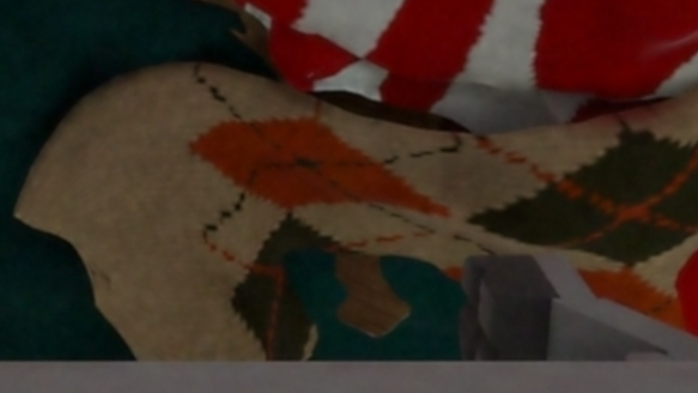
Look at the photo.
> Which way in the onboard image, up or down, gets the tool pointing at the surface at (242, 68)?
Move up in the image.
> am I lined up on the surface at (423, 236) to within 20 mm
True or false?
false
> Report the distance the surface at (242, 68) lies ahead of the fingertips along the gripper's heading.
22 mm forward.
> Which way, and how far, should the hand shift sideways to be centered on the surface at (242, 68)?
My estimate is 6 mm right.
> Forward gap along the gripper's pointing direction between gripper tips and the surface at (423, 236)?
Roughly 31 mm ahead of the tips.
